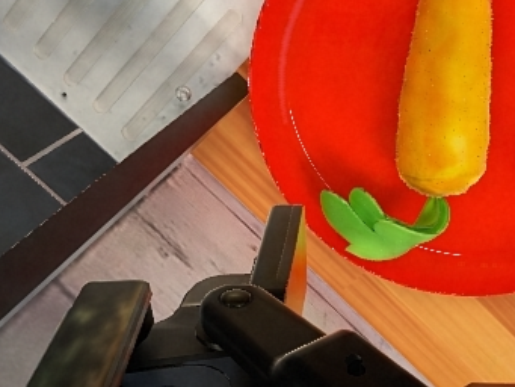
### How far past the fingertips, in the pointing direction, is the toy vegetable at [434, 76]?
about 4.2 inches

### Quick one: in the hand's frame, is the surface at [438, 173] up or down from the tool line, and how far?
down 1.2 inches

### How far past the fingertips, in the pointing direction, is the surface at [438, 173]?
about 3.9 inches

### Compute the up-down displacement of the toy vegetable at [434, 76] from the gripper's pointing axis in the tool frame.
up 0.3 inches

